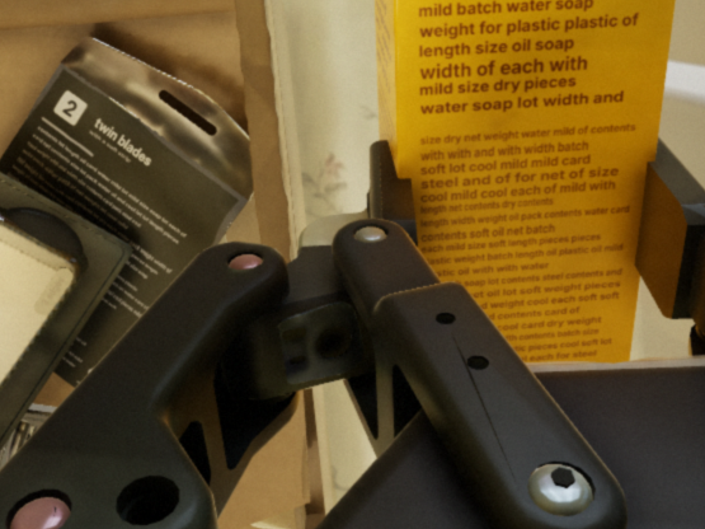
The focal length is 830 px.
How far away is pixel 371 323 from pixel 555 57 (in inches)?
2.35

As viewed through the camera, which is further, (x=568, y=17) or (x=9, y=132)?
(x=9, y=132)

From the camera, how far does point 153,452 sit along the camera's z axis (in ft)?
0.29

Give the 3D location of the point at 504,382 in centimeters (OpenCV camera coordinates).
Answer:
(1.6, 1.2, 8.7)

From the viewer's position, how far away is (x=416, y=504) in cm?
8.3

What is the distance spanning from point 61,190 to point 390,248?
237 millimetres

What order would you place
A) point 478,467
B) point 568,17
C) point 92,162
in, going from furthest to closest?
point 92,162 > point 568,17 > point 478,467

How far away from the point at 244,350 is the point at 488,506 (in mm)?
52

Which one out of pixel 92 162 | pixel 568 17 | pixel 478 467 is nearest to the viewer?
pixel 478 467

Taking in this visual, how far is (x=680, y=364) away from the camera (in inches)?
3.96

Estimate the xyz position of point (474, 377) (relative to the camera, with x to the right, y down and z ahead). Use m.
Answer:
(0.013, 0.012, 0.088)

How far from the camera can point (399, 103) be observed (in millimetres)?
138

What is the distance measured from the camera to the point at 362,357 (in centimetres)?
12.8

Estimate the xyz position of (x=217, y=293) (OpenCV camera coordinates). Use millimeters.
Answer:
(-18, 4, 112)

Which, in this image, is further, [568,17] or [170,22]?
[170,22]

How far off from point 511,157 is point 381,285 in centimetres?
4.6

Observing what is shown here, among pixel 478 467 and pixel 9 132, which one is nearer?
pixel 478 467

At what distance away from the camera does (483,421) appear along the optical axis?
0.272ft

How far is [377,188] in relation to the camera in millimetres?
144

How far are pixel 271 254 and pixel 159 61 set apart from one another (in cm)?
23.7

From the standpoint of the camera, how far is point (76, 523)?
8.0 cm

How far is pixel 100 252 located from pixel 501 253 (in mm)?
198

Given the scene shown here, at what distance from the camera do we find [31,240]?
0.30 m
